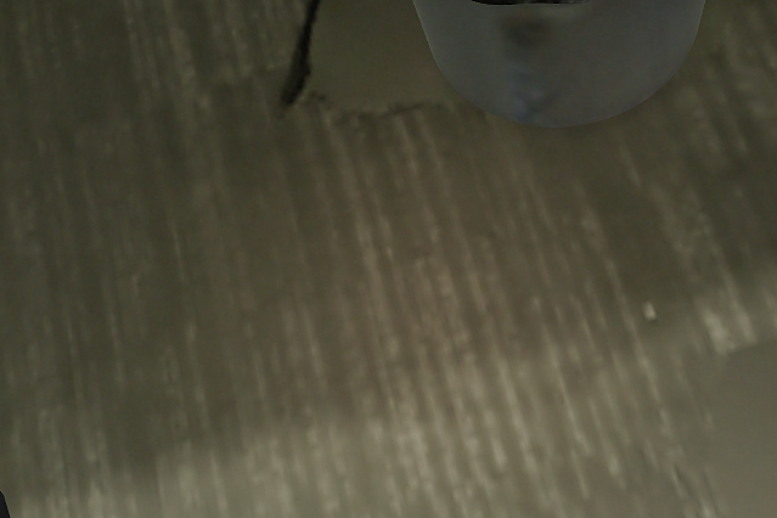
Sideways move to line up with the spot at pixel (x=559, y=15), please.
Laterally, the spot at pixel (x=559, y=15) lies away from the gripper tips by 7.5 cm right.
How big is the sideways gap from the hand to the spot at pixel (x=524, y=13), and which way?
The lateral shift required before the jaws line up with the spot at pixel (x=524, y=13) is 5.8 cm right.
Say how far the tool tip is from the spot at pixel (x=476, y=0).
Measured from the fingertips, the spot at pixel (x=476, y=0) is 43.3 cm away.
How far past the fingertips, in the pointing direction, is the spot at pixel (x=524, y=13)?
Moving straight along its axis, the tool tip reaches the level of the spot at pixel (x=524, y=13) after 43.1 cm.
How much does the wrist need to advance for the fingertips to be even with the spot at pixel (x=559, y=15)?
Measured along the approach axis, the fingertips are short of the spot at pixel (x=559, y=15) by 42.9 cm.
